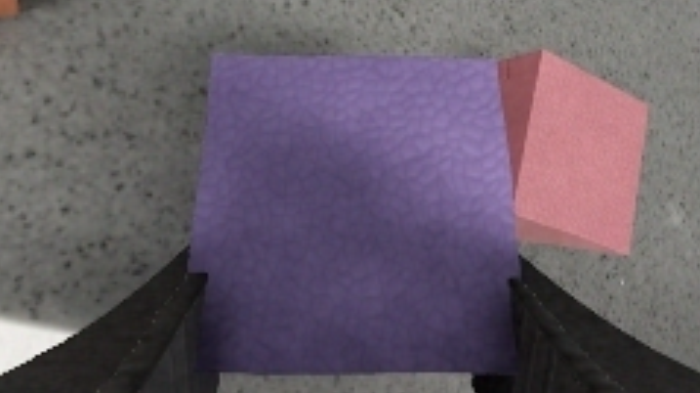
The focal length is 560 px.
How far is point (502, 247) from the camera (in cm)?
10.4
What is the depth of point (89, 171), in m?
0.186
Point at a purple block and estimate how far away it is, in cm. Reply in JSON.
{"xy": [355, 153], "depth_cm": 11.1}
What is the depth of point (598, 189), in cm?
20.8
